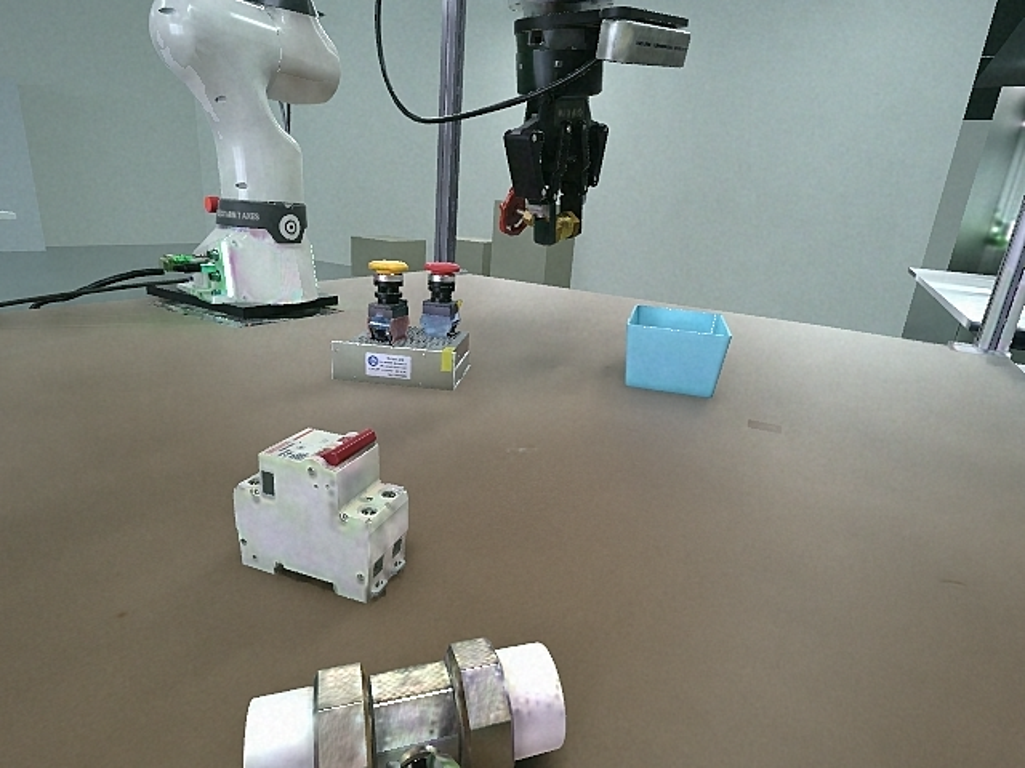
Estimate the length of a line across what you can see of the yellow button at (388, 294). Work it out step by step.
Real span ≈ 8.0 cm
Edges: (388, 261), (388, 340)
Span in the image = 340 - 261 = 79 px
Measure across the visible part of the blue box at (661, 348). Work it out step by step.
Real span ≈ 10.2 cm
Edges: (626, 343), (725, 357)
Span in the image = √((725 - 626)² + (357 - 343)²) = 100 px
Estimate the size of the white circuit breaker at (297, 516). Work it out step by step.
Real span ≈ 8.4 cm
Edges: (235, 516), (408, 516)
Span in the image = 408 - 235 = 173 px
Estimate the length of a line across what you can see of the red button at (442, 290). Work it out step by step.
Real span ≈ 8.0 cm
Edges: (438, 337), (445, 262)
Span in the image = √((445 - 438)² + (337 - 262)²) = 75 px
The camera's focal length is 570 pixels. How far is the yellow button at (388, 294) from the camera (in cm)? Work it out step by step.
Distance from the camera = focal length · real span / span in the image = 570 · 8.0 / 79 = 57.7 cm
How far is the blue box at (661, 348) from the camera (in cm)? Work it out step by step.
Distance from the camera = focal length · real span / span in the image = 570 · 10.2 / 100 = 58.1 cm
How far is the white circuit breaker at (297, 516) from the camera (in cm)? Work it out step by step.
Distance from the camera = focal length · real span / span in the image = 570 · 8.4 / 173 = 27.7 cm
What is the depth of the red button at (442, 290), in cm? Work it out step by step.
Distance from the camera = focal length · real span / span in the image = 570 · 8.0 / 75 = 60.8 cm
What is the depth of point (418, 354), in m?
0.563
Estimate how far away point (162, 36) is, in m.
0.669
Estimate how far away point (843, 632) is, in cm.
27.1
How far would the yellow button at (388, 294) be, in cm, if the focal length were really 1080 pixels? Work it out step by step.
Distance from the camera = focal length · real span / span in the image = 1080 · 8.0 / 79 = 109.4 cm
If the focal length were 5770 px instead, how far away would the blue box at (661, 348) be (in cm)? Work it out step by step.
Distance from the camera = focal length · real span / span in the image = 5770 · 10.2 / 100 = 588.5 cm
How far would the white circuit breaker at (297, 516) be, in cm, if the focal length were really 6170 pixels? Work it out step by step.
Distance from the camera = focal length · real span / span in the image = 6170 · 8.4 / 173 = 299.6 cm
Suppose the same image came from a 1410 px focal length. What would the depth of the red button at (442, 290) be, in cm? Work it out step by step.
Distance from the camera = focal length · real span / span in the image = 1410 · 8.0 / 75 = 150.4 cm
